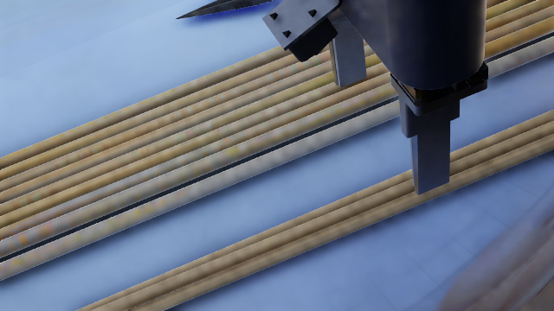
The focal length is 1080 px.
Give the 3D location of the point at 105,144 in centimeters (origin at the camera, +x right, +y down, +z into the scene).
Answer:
(-10.9, -0.7, 68.0)

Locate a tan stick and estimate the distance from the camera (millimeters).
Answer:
(31, 223), 643 millimeters

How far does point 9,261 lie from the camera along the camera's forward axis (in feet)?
2.040

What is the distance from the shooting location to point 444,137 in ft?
1.789

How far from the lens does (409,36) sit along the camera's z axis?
463 millimetres

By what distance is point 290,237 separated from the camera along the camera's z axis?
1.994 ft

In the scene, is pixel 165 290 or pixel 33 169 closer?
pixel 165 290

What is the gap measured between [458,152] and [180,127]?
0.576ft

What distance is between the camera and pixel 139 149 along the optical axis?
672 mm

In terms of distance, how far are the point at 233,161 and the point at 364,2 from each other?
20.1 cm

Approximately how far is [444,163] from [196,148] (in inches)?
6.94

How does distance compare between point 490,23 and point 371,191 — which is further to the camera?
point 490,23

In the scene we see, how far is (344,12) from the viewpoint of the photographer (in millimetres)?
524

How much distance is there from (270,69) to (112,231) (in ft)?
0.516

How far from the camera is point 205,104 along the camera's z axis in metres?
0.694

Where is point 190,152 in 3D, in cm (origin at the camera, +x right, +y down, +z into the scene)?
(-5.3, -0.2, 66.5)

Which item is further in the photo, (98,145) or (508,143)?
(98,145)

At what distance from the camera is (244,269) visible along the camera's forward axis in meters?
0.599
